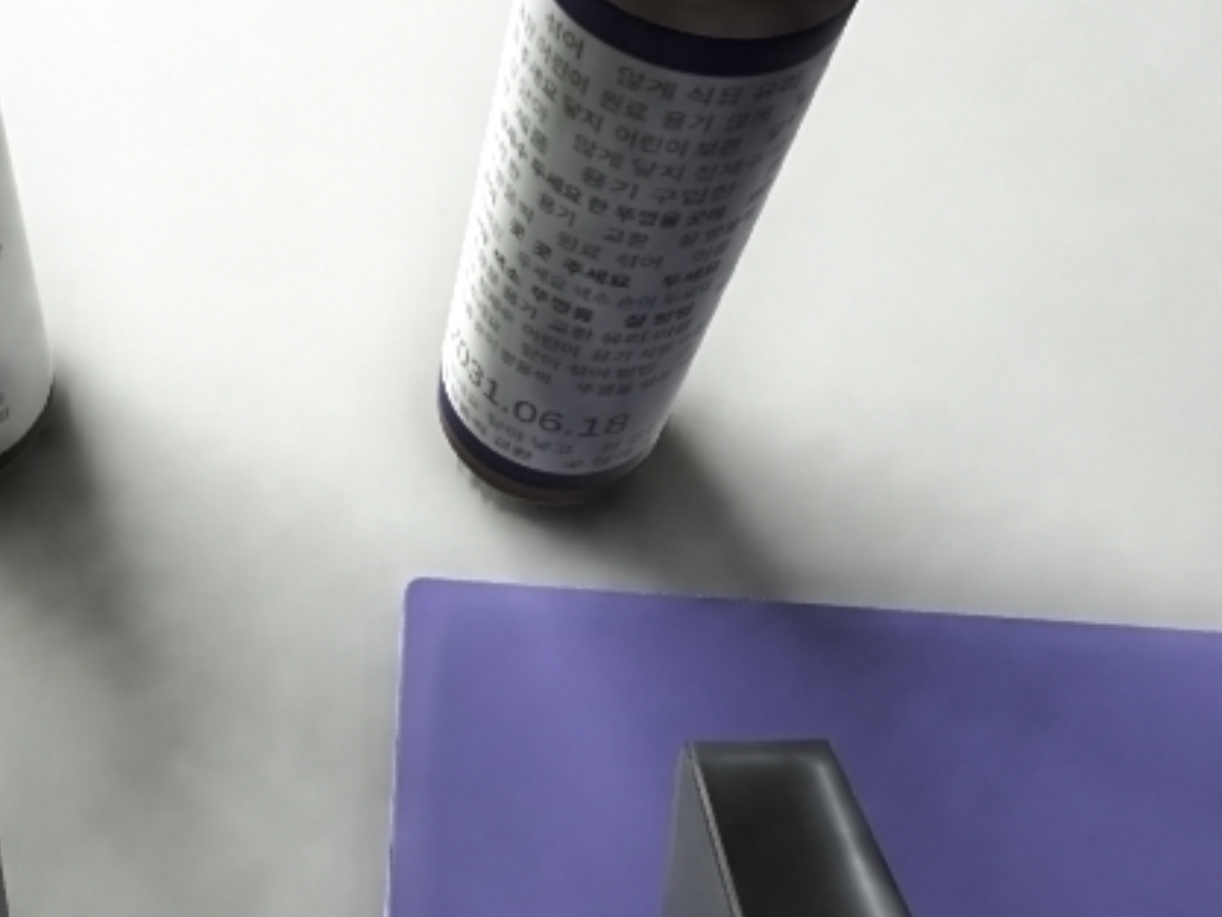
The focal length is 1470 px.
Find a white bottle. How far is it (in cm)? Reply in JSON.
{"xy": [654, 54], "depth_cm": 9.0}
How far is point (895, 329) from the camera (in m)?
0.15
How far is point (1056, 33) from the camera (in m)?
0.18
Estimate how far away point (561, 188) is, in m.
0.10
